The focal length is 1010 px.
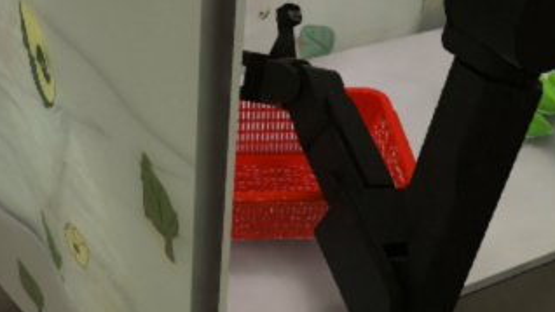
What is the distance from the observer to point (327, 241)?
1.185m

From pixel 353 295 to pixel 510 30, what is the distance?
14.19 inches

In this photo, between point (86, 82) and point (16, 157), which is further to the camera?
point (16, 157)

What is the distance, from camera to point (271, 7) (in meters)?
1.699

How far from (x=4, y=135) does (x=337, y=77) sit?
433 mm

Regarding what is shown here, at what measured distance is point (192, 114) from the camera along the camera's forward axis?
2.633 ft

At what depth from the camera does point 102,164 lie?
1.005m

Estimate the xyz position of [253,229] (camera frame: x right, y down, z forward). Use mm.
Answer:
(-31, 98, 1344)

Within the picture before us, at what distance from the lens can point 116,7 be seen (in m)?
0.856

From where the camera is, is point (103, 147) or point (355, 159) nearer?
point (103, 147)

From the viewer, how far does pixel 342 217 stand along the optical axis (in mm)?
1159

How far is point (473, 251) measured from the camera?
1095 mm

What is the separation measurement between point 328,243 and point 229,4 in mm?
596

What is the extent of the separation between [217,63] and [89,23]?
31.7 cm

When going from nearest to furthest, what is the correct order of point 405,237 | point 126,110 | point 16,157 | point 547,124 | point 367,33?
point 126,110 → point 405,237 → point 16,157 → point 547,124 → point 367,33

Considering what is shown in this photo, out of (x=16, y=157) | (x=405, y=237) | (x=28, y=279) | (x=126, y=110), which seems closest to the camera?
(x=126, y=110)

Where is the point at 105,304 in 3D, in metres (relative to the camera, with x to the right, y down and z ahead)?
(-0.193, 0.167, 1.132)

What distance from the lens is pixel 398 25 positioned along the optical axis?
6.219ft

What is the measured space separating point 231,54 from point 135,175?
0.992 ft

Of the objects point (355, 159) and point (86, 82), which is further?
point (355, 159)

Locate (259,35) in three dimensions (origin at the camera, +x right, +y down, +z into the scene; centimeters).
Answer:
(-3.1, -20.4, 172.6)

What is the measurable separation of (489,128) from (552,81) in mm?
752

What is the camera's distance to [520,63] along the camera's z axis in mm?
981
